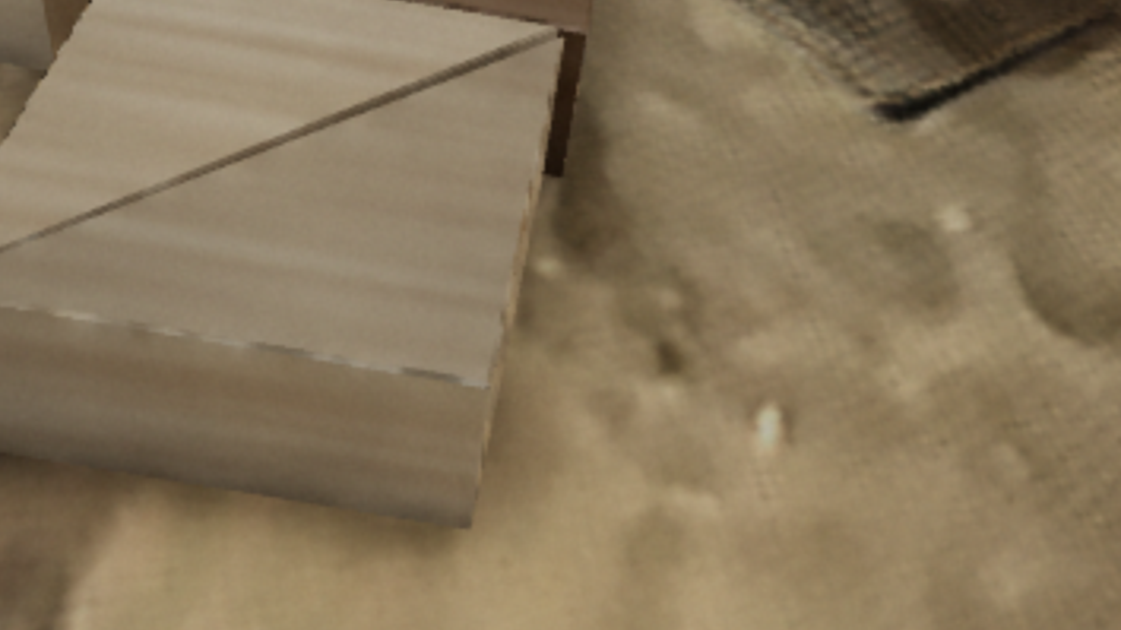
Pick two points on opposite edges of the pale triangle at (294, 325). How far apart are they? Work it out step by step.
Physical size ≈ 3.6 cm
Edge pixels: (232, 164), (366, 512)
Size in pixels = √((366 − 232)² + (512 − 164)²) = 373 px
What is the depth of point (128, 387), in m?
0.119
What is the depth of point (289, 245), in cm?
12.2
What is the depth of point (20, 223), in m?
0.119
